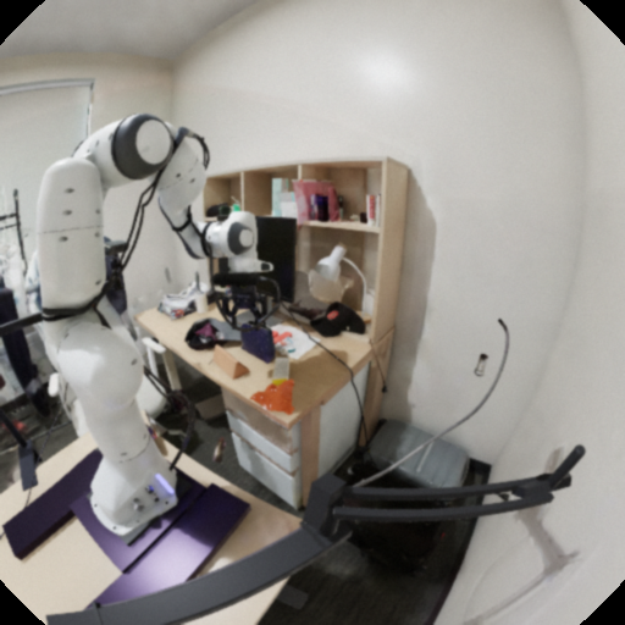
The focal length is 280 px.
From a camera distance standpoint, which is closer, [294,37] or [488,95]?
[488,95]

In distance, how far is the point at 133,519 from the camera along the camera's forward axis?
0.373 m

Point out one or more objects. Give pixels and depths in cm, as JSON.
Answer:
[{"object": "orange plastic bag", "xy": [283, 396], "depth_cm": 84.1}, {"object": "black cap", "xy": [338, 314], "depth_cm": 127.5}]

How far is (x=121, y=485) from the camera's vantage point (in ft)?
1.213

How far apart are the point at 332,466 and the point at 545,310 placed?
4.161ft

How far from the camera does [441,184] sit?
1011 millimetres

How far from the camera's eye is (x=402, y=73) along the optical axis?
2.947 ft

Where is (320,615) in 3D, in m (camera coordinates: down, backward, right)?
(1.198, -0.654, 0.031)

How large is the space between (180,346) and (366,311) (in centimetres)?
92.1

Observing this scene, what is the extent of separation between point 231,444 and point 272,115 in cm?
198.3

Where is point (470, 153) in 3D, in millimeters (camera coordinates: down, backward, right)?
(-638, -887, 633)

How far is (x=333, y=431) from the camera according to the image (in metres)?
1.209

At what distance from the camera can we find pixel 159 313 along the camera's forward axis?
57.72 inches

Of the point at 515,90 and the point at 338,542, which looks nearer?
the point at 338,542

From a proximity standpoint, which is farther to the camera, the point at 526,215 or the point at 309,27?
the point at 309,27

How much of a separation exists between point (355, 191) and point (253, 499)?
4.085 ft

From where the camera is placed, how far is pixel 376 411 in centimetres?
152.0

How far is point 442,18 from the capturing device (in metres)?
0.661
